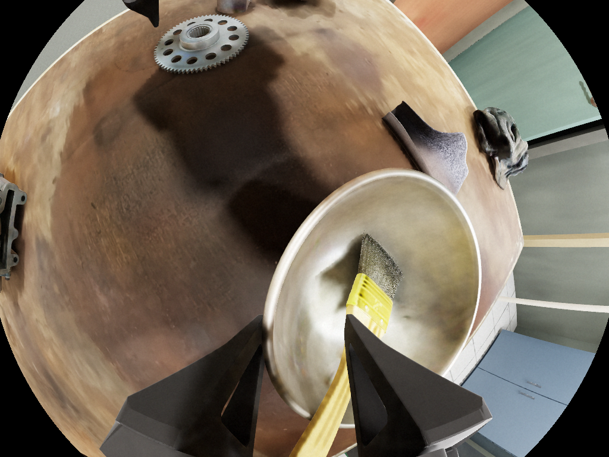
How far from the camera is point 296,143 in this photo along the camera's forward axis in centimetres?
17.7

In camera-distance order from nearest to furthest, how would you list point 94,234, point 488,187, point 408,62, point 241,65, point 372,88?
point 94,234, point 241,65, point 372,88, point 408,62, point 488,187

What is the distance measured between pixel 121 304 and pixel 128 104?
7.35 inches

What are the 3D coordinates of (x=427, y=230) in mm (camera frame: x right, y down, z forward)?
(100, 2, 158)

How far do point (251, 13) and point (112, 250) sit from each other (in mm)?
300

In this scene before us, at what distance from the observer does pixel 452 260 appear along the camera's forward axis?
0.153m

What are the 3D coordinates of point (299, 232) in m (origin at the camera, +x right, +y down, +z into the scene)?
(-0.002, 0.002, 0.091)

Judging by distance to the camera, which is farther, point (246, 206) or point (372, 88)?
point (372, 88)

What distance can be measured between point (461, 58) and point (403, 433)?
1.743 m

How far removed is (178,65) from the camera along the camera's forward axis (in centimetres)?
14.7

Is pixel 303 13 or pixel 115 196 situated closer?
pixel 115 196

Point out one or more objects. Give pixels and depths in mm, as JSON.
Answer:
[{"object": "silver gear wheel", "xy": [213, 44], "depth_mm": 156}, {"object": "curled grey sandpaper", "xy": [426, 156], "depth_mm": 208}, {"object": "yellow paint brush", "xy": [379, 290], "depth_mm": 154}]

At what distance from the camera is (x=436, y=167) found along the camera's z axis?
212mm

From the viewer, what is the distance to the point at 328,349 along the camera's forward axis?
164mm

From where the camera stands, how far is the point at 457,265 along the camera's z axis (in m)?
0.151

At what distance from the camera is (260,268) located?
0.167 metres

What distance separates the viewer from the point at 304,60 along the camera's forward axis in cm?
18.3

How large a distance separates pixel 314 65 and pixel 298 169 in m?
0.123
